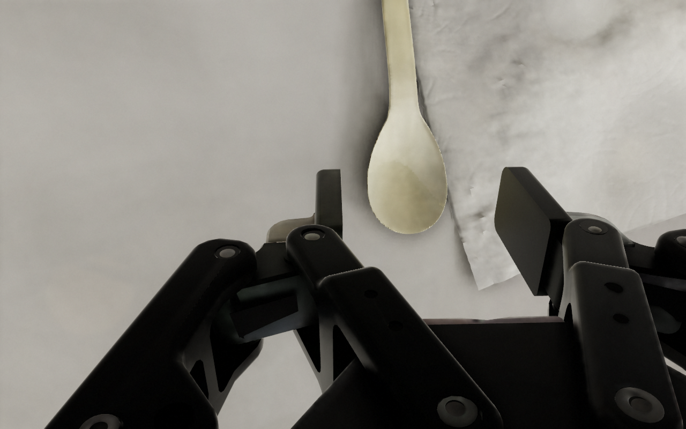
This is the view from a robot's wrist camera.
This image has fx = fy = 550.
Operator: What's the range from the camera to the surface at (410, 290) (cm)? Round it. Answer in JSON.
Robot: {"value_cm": 25}
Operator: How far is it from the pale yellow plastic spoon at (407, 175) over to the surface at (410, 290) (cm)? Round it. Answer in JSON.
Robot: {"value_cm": 5}
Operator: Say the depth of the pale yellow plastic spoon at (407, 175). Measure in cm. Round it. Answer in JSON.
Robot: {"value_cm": 24}
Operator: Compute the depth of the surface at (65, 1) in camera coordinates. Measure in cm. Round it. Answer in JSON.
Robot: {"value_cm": 22}
